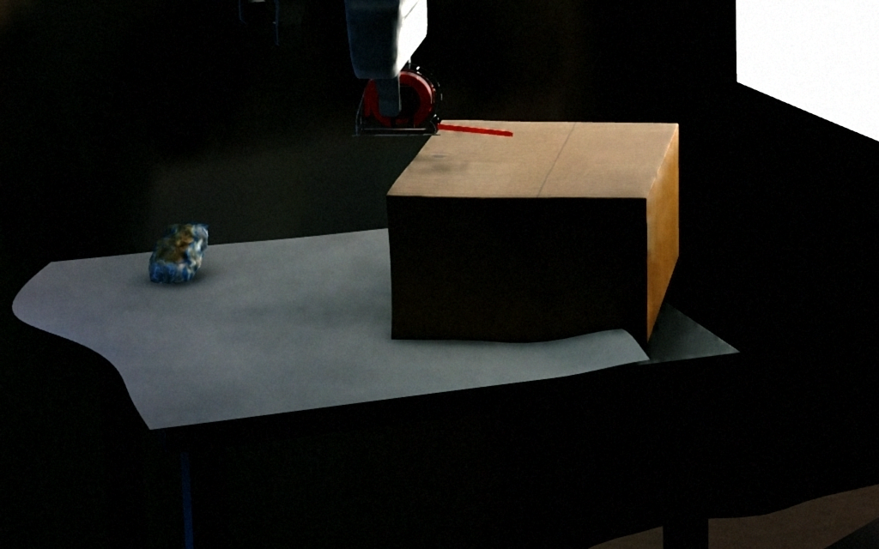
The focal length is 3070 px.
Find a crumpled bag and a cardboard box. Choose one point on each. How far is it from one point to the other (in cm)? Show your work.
Crumpled bag: at (172, 262), depth ≈ 276.8 cm
Cardboard box: at (540, 238), depth ≈ 253.3 cm
Offset in the image plane ≈ 32.4 cm
Depth offset = 276.8 − 253.3 = 23.5 cm
Total distance = √(offset in the image plane² + depth offset²) = √(32.4² + 23.5²) = 40.0 cm
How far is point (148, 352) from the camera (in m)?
2.566
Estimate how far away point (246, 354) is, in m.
2.550
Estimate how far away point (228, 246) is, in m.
2.891
